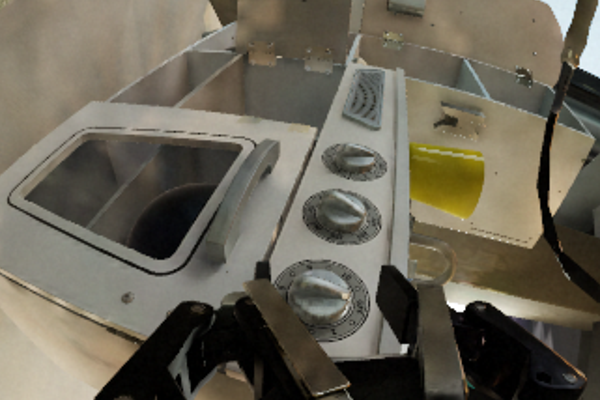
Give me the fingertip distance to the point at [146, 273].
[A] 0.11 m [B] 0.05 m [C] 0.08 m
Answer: [A] 0.11 m
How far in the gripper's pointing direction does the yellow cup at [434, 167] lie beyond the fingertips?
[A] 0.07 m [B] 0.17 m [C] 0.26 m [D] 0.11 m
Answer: [B] 0.17 m
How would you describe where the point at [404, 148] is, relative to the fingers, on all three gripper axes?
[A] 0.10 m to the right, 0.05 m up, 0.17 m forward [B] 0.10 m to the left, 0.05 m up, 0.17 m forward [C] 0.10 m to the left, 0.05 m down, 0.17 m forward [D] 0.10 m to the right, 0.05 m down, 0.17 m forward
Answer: [A] 0.10 m to the right, 0.05 m up, 0.17 m forward
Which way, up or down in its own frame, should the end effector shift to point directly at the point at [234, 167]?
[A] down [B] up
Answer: [B] up
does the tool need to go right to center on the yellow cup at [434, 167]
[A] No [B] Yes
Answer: [B] Yes
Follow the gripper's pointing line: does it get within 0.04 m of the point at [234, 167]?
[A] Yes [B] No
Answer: [B] No
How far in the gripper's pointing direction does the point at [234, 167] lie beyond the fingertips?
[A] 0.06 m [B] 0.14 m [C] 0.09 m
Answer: [B] 0.14 m
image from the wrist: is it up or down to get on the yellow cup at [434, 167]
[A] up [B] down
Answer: [A] up
